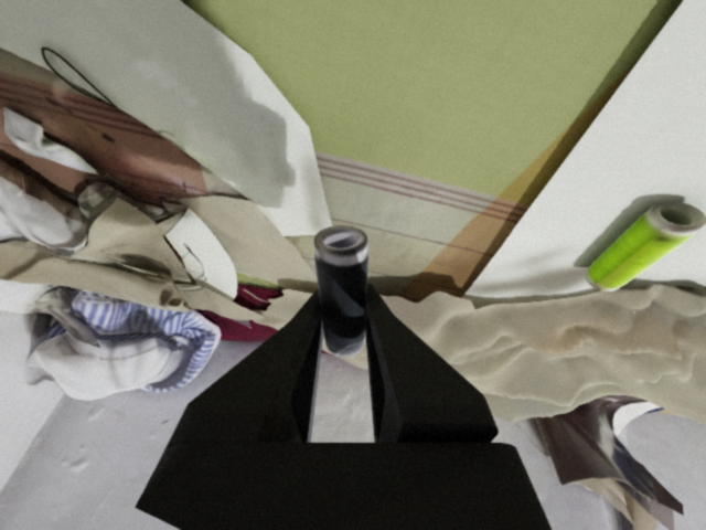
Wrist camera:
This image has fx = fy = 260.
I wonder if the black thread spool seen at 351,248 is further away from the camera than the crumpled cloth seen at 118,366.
no

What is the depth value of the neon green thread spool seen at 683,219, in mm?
133 millimeters

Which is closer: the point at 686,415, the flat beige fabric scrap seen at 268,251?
the flat beige fabric scrap seen at 268,251

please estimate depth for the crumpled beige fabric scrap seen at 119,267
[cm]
23.7 centimeters

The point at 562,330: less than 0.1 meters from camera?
no

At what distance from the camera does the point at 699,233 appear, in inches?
5.9 inches

